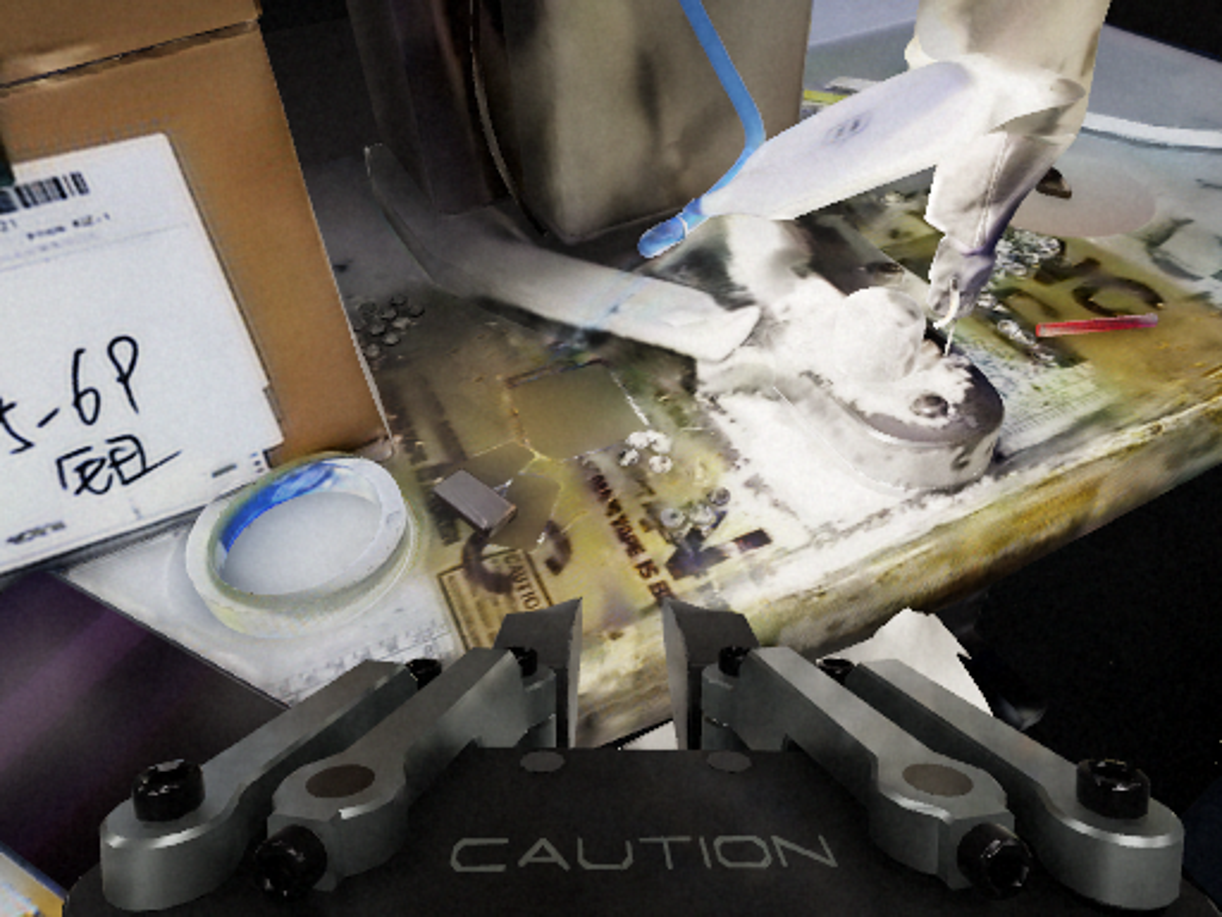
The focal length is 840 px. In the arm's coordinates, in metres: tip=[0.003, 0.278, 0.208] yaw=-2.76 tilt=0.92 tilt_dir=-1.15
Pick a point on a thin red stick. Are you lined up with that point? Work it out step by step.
Thin red stick: at (1151, 321)
Going straight down, the gripper lands: below the picture
Gap right in the picture ≈ 0.275 m
Gap up in the picture ≈ 0.257 m
Picture right, in the arm's axes = (cos(yaw), sin(yaw)) = (cos(-2.76), sin(-2.76)) = (-0.928, -0.372)
Picture up, in the arm's axes = (-sin(yaw), cos(yaw)) = (0.372, -0.928)
Move = gap right * picture right + gap up * picture up = 0.275 * (-0.928, -0.372) + 0.257 * (0.372, -0.928) = (-0.160, -0.341) m
New position = tip + move = (0.003, 0.278) + (-0.160, -0.341) = (-0.157, -0.063) m
Length of the move = sqrt((-0.160)^2 + (-0.341)^2) = 0.377 m
Lined up (within 0.02 m)? 0.377 >= 0.02, so no
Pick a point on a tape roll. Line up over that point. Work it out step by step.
Tape roll: at (232, 507)
Going straight down, the gripper lands: below the picture
Gap right in the picture ≈ -0.173 m
Gap up in the picture ≈ 0.137 m
Picture right, in the arm's axes = (cos(yaw), sin(yaw)) = (cos(-2.76), sin(-2.76)) = (-0.928, -0.372)
Picture up, in the arm's axes = (-sin(yaw), cos(yaw)) = (0.372, -0.928)
Move = gap right * picture right + gap up * picture up = -0.173 * (-0.928, -0.372) + 0.137 * (0.372, -0.928) = (0.212, -0.063) m
New position = tip + move = (0.003, 0.278) + (0.212, -0.063) = (0.215, 0.215) m
Length of the move = sqrt(0.212^2 + (-0.063)^2) = 0.221 m
Lined up to begin with (within 0.02 m)? 0.221 >= 0.02, so no
